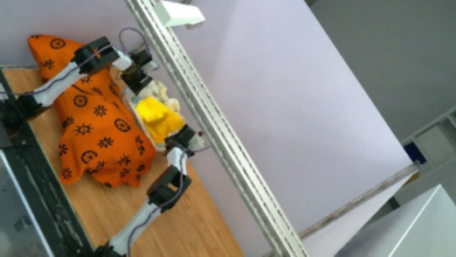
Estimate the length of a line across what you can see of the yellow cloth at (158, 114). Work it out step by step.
Real size: about 18.9 cm
Opposite edges: (149, 97), (169, 132)
Size in the image = sqrt((169 - 149)^2 + (132 - 97)^2) = 40 px
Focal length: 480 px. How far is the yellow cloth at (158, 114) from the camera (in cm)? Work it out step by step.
Distance = focal length * real size / size in the image = 480 * 18.9 / 40 = 226.8 cm
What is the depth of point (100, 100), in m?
1.87
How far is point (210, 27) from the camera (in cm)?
226.9
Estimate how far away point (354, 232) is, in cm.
120.5
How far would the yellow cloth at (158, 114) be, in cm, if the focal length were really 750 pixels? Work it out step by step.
Distance = focal length * real size / size in the image = 750 * 18.9 / 40 = 354.4 cm
